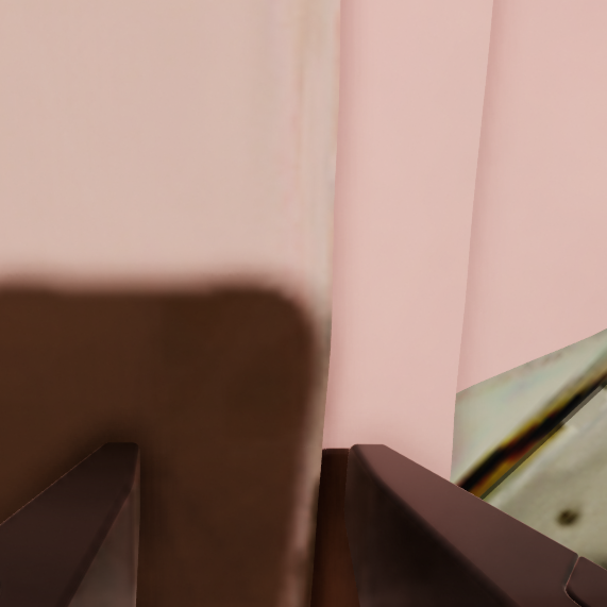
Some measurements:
To aim straight at point (399,74), how far up or down in the end effector's frame should the gripper travel? (in cm) Number only. Use signs: + is up.
Answer: 4.8
What is the two-direction offset between the gripper axis and point (593,94)? (in cm) Number only. Positive means right and up.
Answer: (4.2, 4.6)
What distance separates point (399,74) from the camera? (in cm) Number only.
Answer: 10.1
How far must the jaws travel forward to reach the level of point (593,94)? (in cm) Number only.
Answer: 1.1
need to line the fingers up with point (399,74), which way, left or right?
Answer: right
